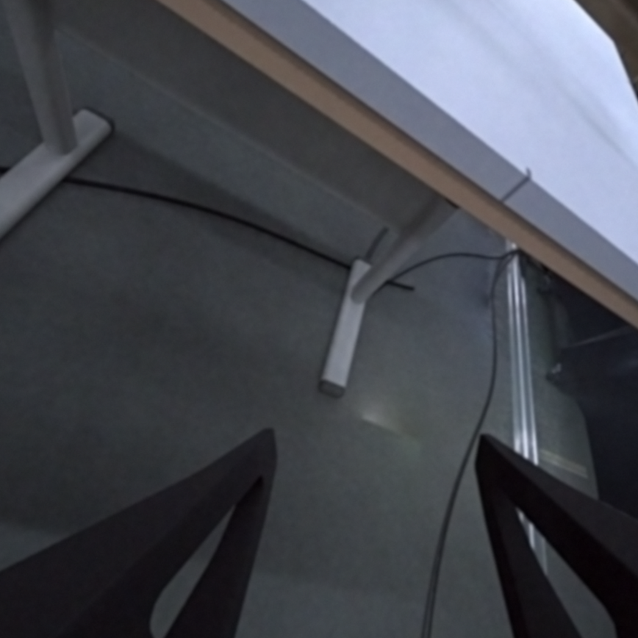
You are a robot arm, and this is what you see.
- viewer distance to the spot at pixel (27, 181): 76.4 centimeters
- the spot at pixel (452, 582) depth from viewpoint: 72.4 centimeters
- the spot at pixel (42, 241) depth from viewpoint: 75.8 centimeters
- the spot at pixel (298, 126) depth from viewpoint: 64.6 centimeters
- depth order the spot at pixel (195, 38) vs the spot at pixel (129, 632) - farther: the spot at pixel (195, 38)
